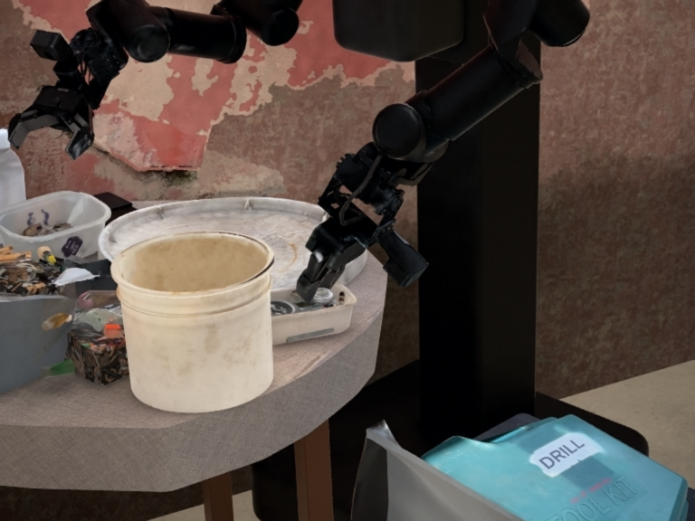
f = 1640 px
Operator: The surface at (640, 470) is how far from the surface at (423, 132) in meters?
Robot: 0.59 metres
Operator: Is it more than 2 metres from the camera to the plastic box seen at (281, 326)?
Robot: yes
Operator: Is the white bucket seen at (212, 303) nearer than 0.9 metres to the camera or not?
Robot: no
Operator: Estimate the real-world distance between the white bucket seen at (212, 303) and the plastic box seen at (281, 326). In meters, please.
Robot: 0.24 metres
